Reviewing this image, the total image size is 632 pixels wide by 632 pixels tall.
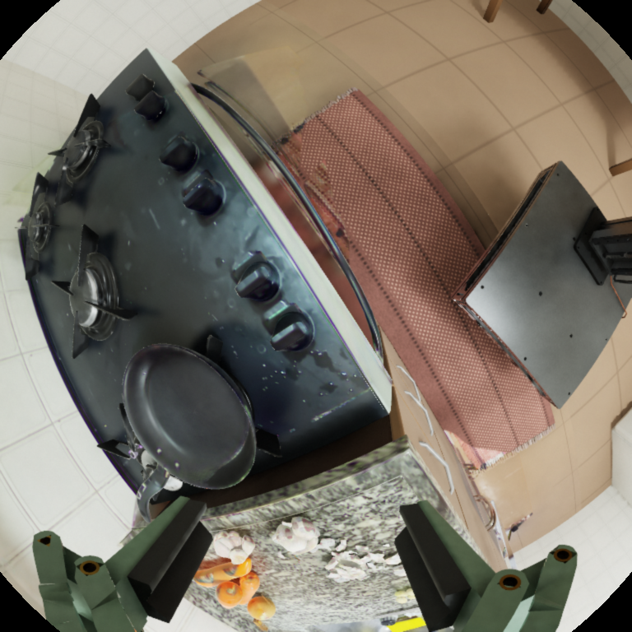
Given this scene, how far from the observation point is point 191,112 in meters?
0.288

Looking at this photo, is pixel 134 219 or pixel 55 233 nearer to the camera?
pixel 134 219

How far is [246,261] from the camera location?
30.0 centimetres

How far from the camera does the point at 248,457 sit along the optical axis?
0.275 m

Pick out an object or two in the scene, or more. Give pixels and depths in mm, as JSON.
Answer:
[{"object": "black frying pan", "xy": [213, 414], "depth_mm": 291}, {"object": "pan support", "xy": [112, 448], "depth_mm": 364}, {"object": "burner cover", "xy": [88, 285], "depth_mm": 319}]

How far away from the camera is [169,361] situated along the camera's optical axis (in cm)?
29.0

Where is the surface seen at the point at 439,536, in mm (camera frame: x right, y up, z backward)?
(41, -72, -65)

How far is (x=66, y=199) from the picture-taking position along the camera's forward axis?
1.088ft

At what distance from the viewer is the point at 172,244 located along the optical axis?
12.36 inches

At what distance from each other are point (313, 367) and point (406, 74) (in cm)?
131.6

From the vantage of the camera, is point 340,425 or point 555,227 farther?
point 555,227

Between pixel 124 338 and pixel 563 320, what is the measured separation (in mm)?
1035

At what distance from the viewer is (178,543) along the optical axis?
2.40 inches

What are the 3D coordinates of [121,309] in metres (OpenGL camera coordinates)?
(-0.275, 0.009, -0.330)

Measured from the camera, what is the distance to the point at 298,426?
0.318m

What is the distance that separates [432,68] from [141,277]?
1.403 metres

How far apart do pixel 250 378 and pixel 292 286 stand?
0.120 m
